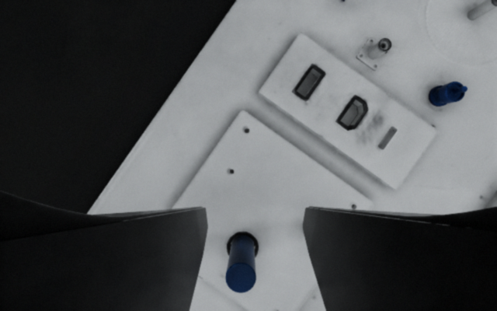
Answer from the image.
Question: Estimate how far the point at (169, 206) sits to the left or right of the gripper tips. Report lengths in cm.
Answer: Left 6.0 centimeters

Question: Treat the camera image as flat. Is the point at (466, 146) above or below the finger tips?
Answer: Above

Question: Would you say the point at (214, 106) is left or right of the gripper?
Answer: Left

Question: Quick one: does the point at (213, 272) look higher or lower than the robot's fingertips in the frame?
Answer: Lower

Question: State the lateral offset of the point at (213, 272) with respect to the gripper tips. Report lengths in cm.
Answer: Left 2.7 centimeters

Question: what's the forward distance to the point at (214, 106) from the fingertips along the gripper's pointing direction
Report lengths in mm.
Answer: Approximately 95 millimeters

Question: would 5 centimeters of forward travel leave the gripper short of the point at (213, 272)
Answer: No

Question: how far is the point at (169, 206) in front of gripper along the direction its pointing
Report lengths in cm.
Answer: Approximately 5.8 centimeters

